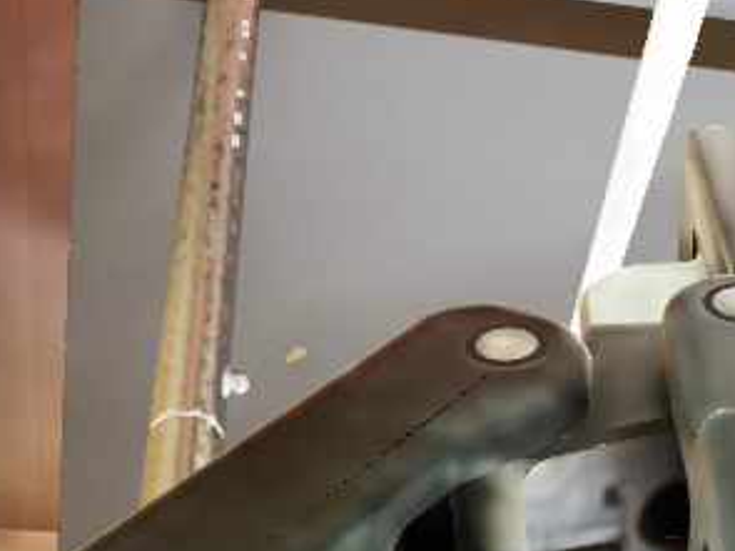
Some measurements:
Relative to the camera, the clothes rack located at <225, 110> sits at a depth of 69.8 cm.
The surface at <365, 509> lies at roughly 10.6 cm from the camera.
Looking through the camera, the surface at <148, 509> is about 10.5 cm away.
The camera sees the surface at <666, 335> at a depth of 12.5 cm.
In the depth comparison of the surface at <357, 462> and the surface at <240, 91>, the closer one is the surface at <357, 462>.
